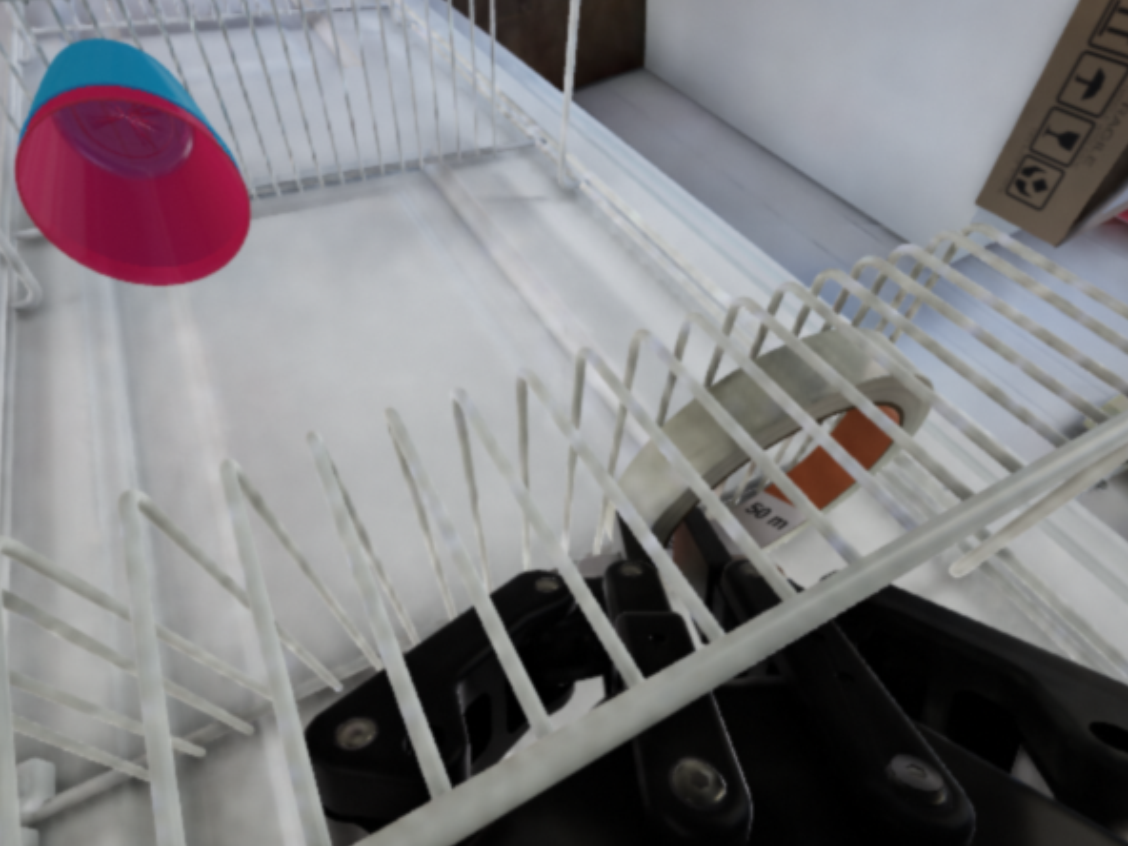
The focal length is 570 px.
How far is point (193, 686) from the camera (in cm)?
18.8
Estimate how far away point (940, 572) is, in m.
0.222
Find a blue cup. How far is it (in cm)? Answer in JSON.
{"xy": [103, 61], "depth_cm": 23.2}
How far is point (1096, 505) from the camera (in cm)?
61.4
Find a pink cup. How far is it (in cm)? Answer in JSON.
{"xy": [126, 172], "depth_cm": 28.9}
